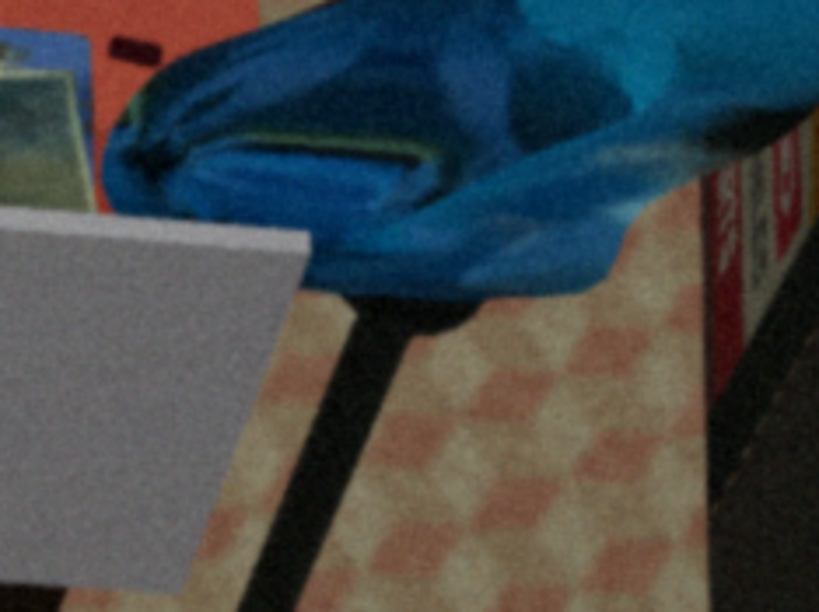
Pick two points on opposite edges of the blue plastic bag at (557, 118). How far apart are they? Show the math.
Real size: about 51.1 cm
Edges: (119, 118), (807, 118)
Apparent size = 807 - 119 = 688 px
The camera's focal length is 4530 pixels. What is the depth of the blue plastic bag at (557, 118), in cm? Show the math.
Distance = focal length * real size / apparent size = 4530 * 51.1 / 688 = 336.5 cm
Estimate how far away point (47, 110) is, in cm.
318.1
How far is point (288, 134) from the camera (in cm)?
329.7
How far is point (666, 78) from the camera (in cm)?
335.1
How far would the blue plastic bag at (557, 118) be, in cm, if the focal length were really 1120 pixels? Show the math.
Distance = focal length * real size / apparent size = 1120 * 51.1 / 688 = 83.2 cm
